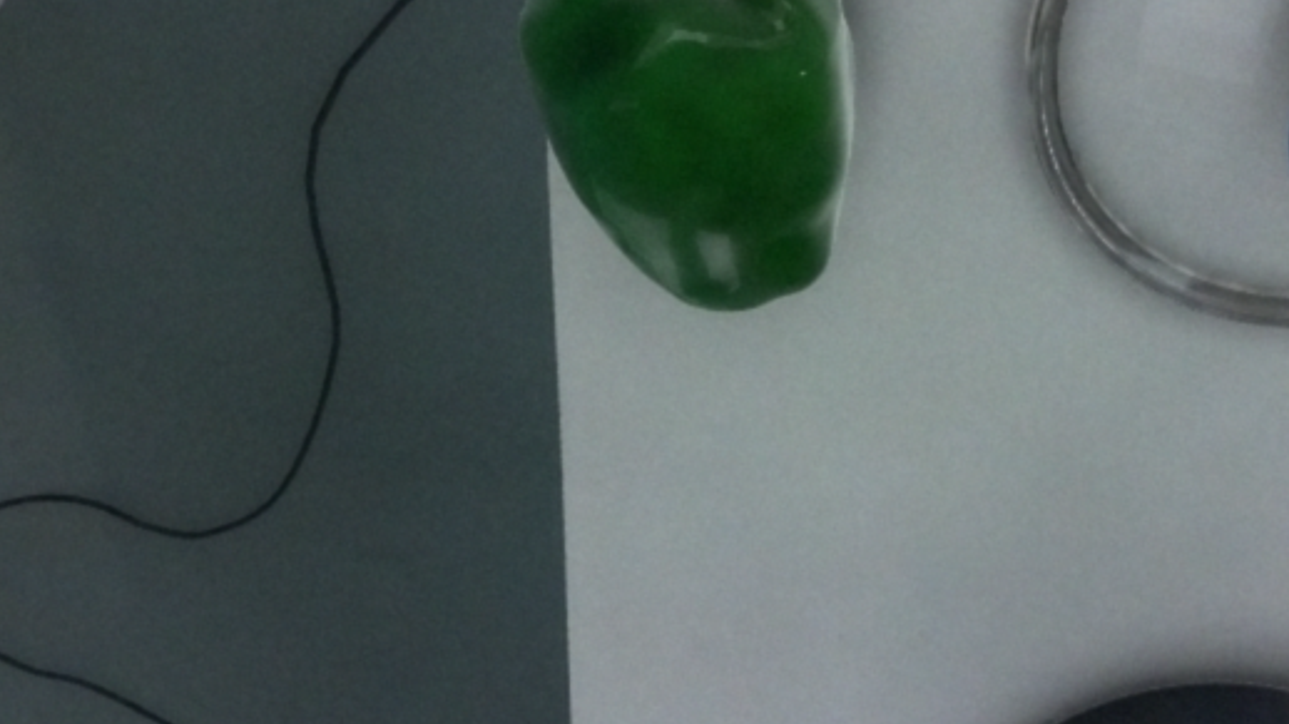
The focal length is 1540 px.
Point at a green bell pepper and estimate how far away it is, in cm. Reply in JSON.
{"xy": [707, 180], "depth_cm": 33.2}
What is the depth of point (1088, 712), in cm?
52.2
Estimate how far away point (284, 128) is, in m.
1.250
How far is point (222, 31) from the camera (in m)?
1.202
